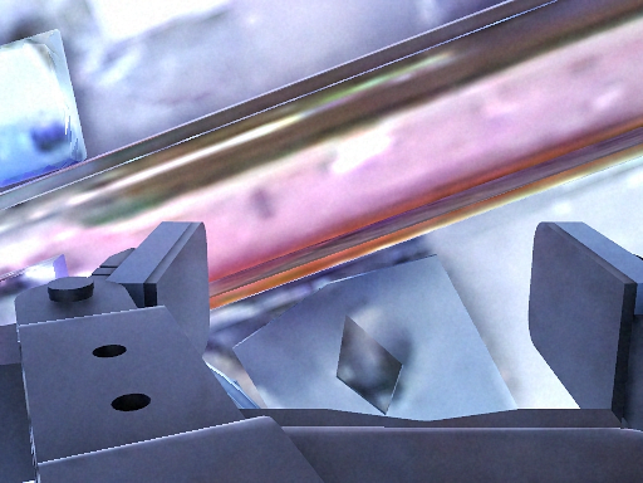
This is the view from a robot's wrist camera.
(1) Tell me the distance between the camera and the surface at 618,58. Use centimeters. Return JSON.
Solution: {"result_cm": 23.2}
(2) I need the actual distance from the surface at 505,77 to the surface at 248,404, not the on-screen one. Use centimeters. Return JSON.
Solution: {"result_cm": 13.6}
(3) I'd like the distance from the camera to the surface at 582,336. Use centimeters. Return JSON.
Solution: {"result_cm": 10.5}
